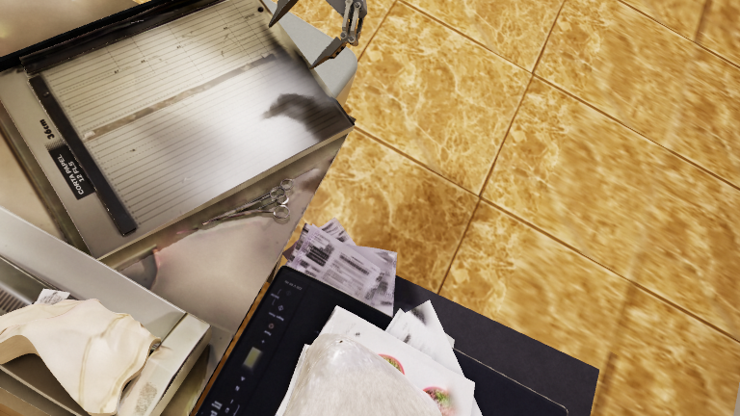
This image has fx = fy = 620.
**Question:** From this vantage point, how far off is the printed shipping label at column 334, row 224?
**Answer:** ~104 cm

**Question:** Depth-wise, the spot at column 376, row 25 or the cream cloth at column 57, row 333: which comes first?
**Answer:** the cream cloth at column 57, row 333

**Question:** What's the depth of the spot at column 409, row 170 in this frame?
**Answer:** ~199 cm

**Question:** What is the direct line distance between the cream cloth at column 57, row 333 and the printed shipping label at column 334, row 224?
**Answer:** ~47 cm

**Question:** what depth is the spot at column 391, row 60 at
**Answer:** ~214 cm

**Question:** distance from the spot at column 376, row 25 to the spot at column 409, row 170?
**Answer:** ~57 cm

